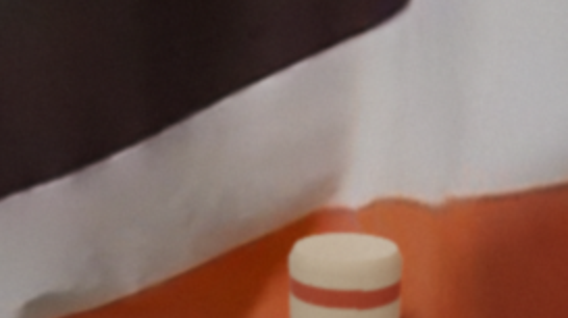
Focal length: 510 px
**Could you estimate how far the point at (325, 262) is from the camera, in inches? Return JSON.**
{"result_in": 4.9}

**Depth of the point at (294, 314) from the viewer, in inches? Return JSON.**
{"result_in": 5.2}

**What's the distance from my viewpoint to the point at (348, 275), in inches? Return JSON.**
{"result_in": 4.8}

